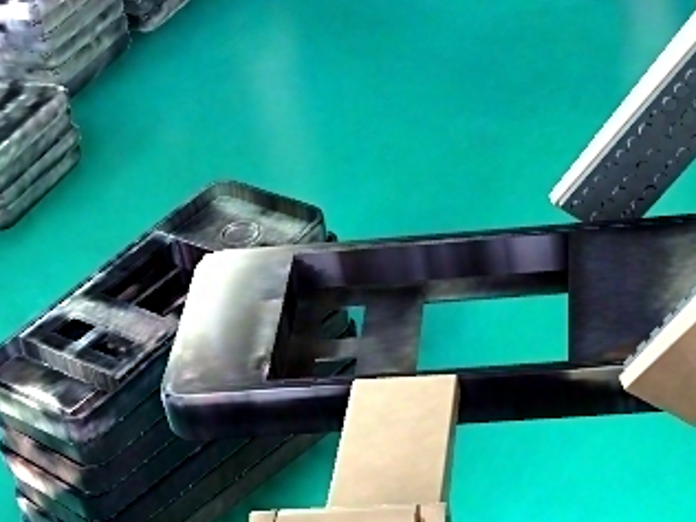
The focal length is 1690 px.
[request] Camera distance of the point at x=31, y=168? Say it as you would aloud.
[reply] Eighty-one centimetres
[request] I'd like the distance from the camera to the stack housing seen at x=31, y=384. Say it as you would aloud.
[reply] Fifty-six centimetres
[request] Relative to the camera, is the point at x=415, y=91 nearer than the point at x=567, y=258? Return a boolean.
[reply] False
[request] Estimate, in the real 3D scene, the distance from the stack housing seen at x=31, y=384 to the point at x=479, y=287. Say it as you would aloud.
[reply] Twenty-one centimetres
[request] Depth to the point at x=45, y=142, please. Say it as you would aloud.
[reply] Eighty-one centimetres
